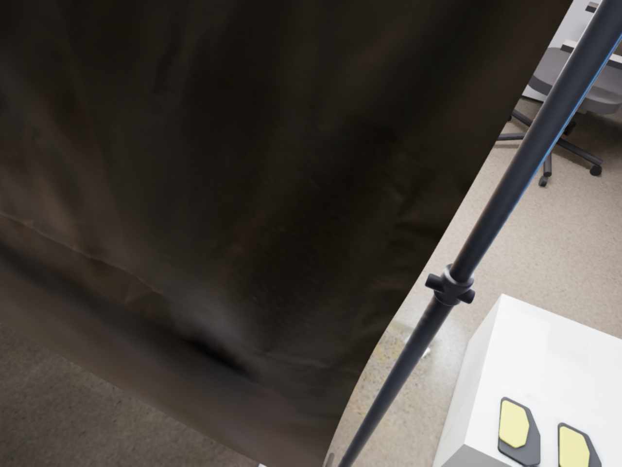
Q1. Is the point at [404, 324] in excess of 0.7 m from the lens?
Options: Yes | No
A1. Yes

Q2. Report the depth value at the point at [398, 330].
Options: 1.7 m | 0.9 m | 3.1 m
A2. 1.7 m

Q3. What's the camera's distance to the point at [486, 399]?
Options: 0.6 m | 1.2 m
A3. 1.2 m

Q4. How far away from the viewer does the point at [581, 356] sit?
Options: 2.5 m | 4.7 m | 1.3 m | 8.7 m
A4. 1.3 m

Q5. How far back from the lens is the point at [252, 113]?
Options: 0.3 m | 0.6 m | 0.8 m | 0.4 m
A5. 0.4 m

Q6. depth from camera for the point at [250, 102]
Options: 0.4 m | 0.6 m | 0.2 m
A6. 0.4 m

Q7. Estimate depth: the point at [375, 79].
A7. 0.3 m.

